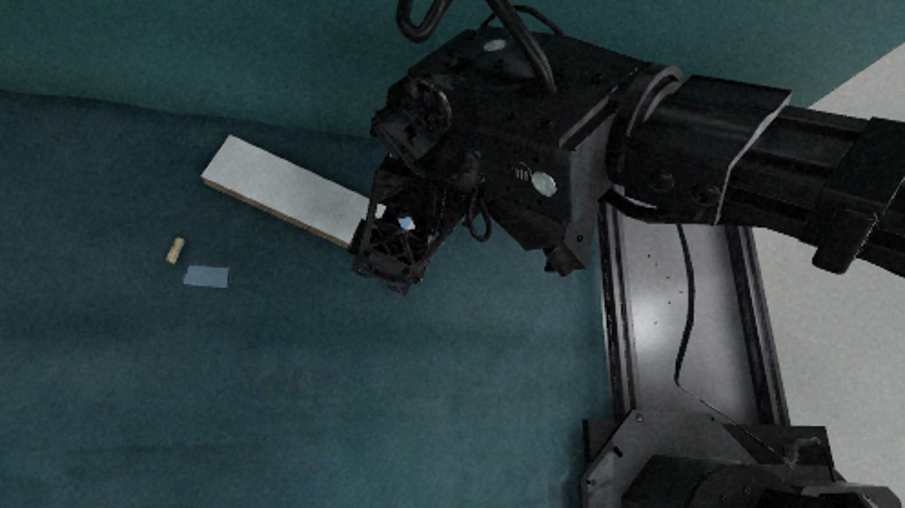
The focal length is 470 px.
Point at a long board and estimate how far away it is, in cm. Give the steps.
Location: (261, 170)
Edges: (275, 215), (297, 165)
Apparent span = sqrt((297 - 275)^2 + (215 - 165)^2) = 55 px
Real span: about 5.5 cm
Distance from the camera = focal length * real span / apparent span = 470 * 5.5 / 55 = 47.0 cm
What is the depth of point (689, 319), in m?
0.280
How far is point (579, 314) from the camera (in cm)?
50.1
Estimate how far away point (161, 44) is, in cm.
42.9
